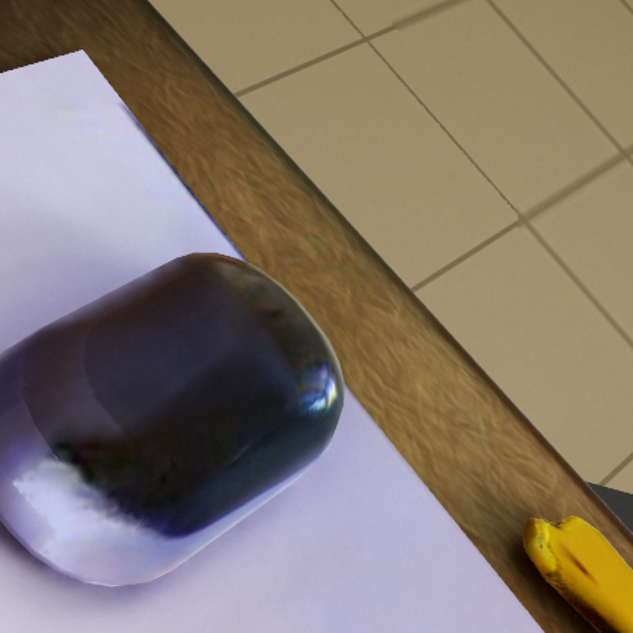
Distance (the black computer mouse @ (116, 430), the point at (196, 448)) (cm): 1.9
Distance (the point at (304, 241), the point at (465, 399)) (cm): 6.3
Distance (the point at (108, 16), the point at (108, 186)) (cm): 6.8
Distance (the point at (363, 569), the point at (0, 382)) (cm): 11.1
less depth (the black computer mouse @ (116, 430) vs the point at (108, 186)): black computer mouse @ (116, 430)
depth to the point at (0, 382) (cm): 42.8
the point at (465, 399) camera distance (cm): 55.2
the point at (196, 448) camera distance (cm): 42.9
